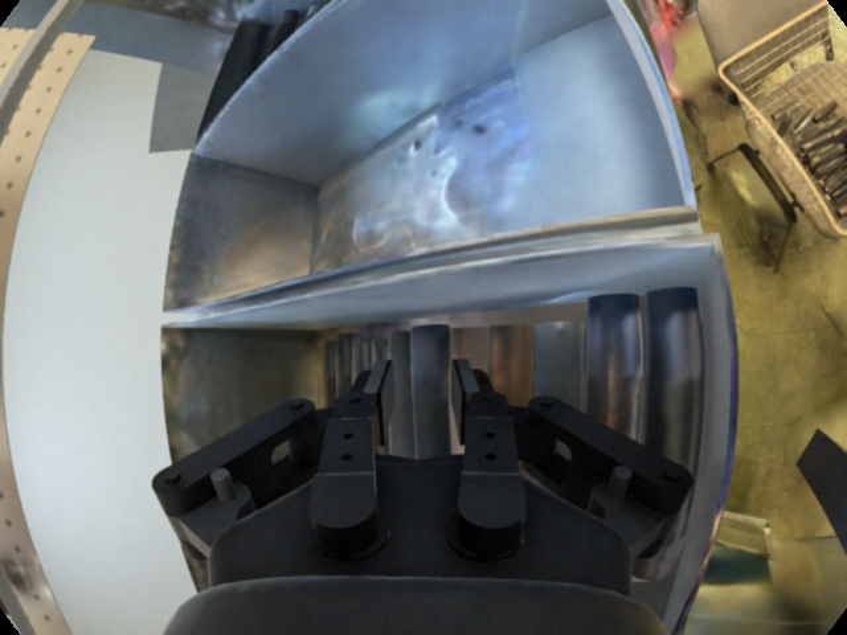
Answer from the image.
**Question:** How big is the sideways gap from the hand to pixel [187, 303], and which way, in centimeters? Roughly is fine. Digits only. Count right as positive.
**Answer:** -18

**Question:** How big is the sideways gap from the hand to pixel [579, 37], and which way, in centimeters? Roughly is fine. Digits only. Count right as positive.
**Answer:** +7

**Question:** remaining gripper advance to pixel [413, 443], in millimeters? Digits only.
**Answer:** 19

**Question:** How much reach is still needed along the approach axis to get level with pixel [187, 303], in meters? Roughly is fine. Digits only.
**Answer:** 0.08

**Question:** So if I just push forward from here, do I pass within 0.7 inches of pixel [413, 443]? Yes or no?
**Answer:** no

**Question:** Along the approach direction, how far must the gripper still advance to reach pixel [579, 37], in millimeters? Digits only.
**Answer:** 9

